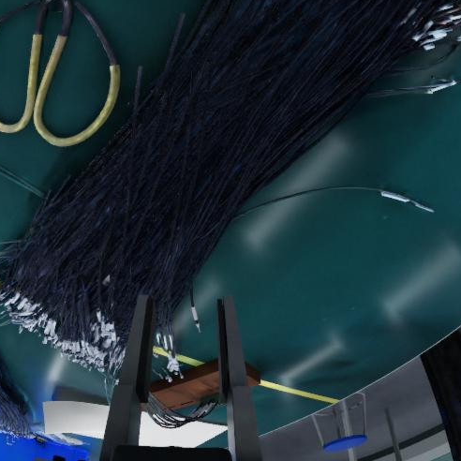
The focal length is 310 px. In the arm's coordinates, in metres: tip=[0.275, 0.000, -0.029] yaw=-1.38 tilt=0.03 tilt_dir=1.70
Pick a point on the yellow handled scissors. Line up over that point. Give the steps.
Yellow handled scissors: pixel (59, 2)
Going straight down, the gripper lands at: (190, 250)
Offset right in the image ≈ -0.058 m
Offset up in the image ≈ 0.132 m
Image right, in the arm's axes = (cos(yaw), sin(yaw)) = (cos(-1.38), sin(-1.38)) = (0.190, -0.982)
Image up, in the arm's axes = (-sin(yaw), cos(yaw)) = (0.982, 0.190)
Move = offset right * image right + offset up * image up = -0.058 * (0.190, -0.982) + 0.132 * (0.982, 0.190) = (0.119, 0.082) m
Goal = tip + move = (0.275, 0.000) + (0.119, 0.082) = (0.394, 0.082) m
Distance to move = sqrt(0.119^2 + 0.082^2) = 0.145 m
Already lined up (within 0.02 m)? 0.145 >= 0.02, so no
